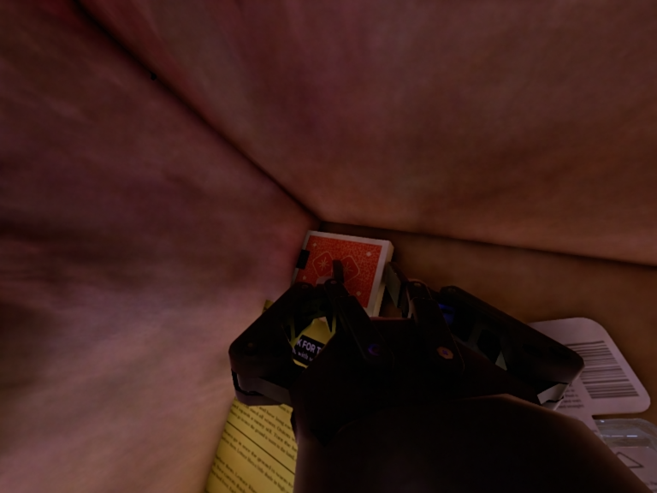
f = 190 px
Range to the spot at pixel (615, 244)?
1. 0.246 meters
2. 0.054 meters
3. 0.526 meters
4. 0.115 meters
4
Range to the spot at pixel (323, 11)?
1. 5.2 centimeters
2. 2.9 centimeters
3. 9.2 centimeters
1
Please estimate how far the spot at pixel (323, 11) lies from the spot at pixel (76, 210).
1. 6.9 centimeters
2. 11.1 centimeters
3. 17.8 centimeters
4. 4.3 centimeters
2
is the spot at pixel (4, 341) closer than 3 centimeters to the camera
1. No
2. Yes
1
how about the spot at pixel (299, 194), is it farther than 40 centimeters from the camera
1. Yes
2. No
2
